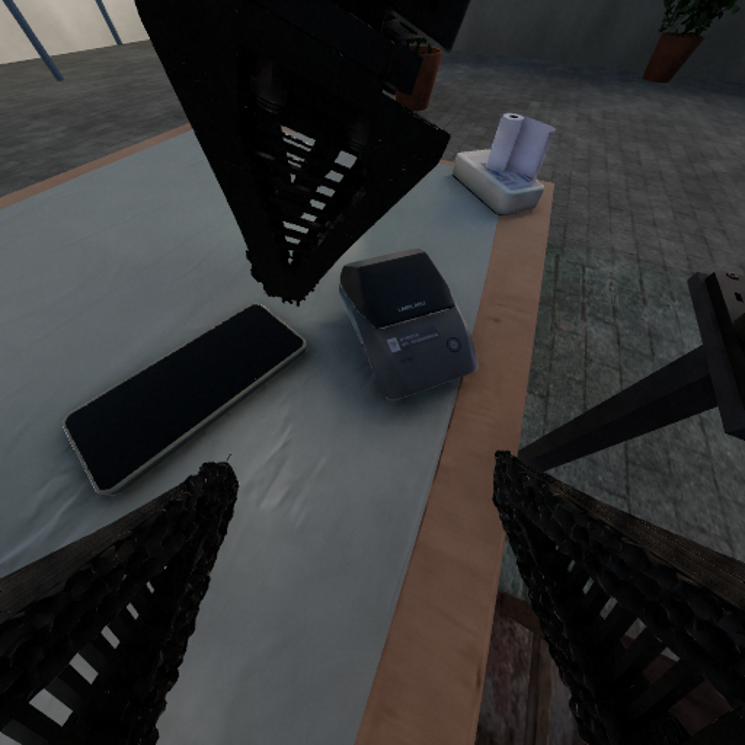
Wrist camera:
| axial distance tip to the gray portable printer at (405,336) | 12.0 cm |
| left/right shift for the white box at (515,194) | 21.1 cm right |
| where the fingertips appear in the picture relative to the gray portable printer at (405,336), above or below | below |
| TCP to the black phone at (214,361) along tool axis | 13.9 cm |
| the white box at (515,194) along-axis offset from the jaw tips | 34.3 cm |
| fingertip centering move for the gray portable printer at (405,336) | 3.3 cm right, 1.1 cm up |
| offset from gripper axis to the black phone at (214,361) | 12.3 cm left, 1.4 cm down |
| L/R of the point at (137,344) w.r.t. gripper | left |
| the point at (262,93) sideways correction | 2.1 cm left |
